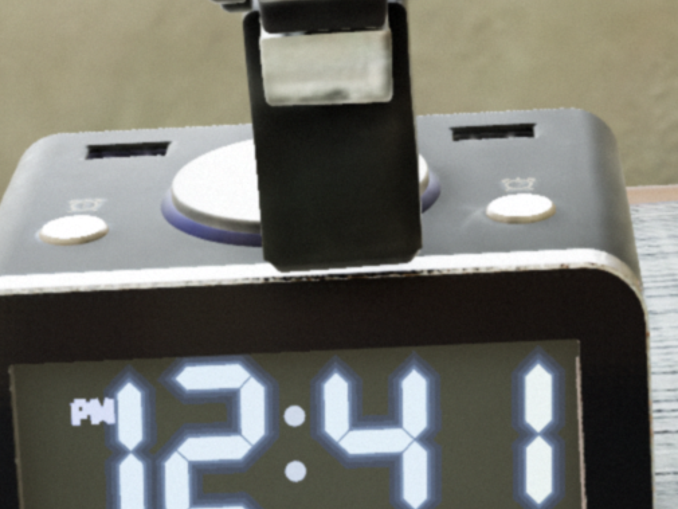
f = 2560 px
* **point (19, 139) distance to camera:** 26.1 in
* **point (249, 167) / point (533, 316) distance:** 2.3 in
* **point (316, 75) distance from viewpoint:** 12.6 in
